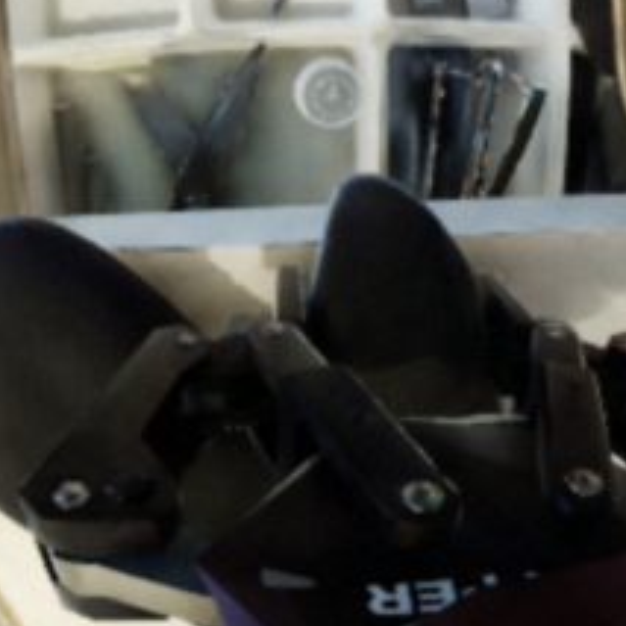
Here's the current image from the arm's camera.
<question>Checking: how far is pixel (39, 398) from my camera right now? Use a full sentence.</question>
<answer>Relative to the camera, pixel (39, 398) sits at a depth of 14.1 cm.</answer>
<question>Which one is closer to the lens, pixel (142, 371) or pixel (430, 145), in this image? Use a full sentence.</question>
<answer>The nearer to the camera, of pixel (142, 371) and pixel (430, 145), is pixel (142, 371).</answer>
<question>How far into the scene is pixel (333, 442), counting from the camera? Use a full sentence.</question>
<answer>Looking through the camera, pixel (333, 442) is about 8.6 cm away.</answer>
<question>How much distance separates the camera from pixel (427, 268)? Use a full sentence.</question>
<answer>The estimated depth of pixel (427, 268) from the camera is 13.4 cm.</answer>
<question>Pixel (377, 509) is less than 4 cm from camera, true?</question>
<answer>No</answer>
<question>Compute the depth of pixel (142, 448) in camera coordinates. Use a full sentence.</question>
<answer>The depth of pixel (142, 448) is 8.5 cm.</answer>
